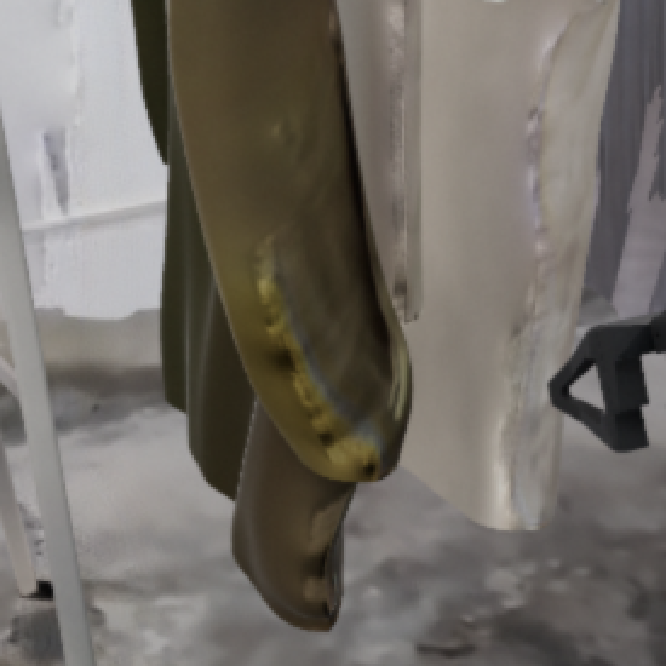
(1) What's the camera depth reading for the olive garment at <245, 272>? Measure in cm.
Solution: ~64.1 cm
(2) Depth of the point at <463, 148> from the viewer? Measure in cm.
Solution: ~77.2 cm
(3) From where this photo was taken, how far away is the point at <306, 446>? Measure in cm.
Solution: ~71.4 cm
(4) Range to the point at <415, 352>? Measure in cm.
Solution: ~94.0 cm
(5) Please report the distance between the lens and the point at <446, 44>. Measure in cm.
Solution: ~76.8 cm
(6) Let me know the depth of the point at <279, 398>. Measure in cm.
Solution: ~68.6 cm
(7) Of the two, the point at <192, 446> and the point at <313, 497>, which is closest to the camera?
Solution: the point at <313, 497>
